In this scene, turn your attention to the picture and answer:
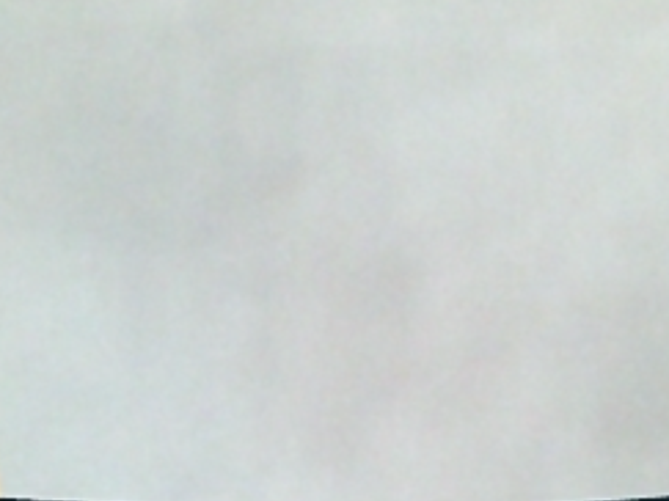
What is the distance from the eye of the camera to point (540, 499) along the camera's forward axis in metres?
0.11

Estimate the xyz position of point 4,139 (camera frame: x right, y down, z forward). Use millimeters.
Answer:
(-18, -6, 93)

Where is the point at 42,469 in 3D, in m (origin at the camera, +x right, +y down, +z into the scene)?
(-0.019, 0.014, 0.107)

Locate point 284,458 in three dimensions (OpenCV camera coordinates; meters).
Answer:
(-0.003, 0.013, 0.105)

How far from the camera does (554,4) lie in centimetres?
8.7

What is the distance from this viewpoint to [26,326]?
10.1 centimetres

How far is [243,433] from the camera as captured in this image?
10.4 centimetres

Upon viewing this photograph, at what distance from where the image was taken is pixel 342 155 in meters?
0.09

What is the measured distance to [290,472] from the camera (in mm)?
105

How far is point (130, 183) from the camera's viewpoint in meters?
0.09

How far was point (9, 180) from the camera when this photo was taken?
0.10m

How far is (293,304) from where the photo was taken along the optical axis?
0.321 feet
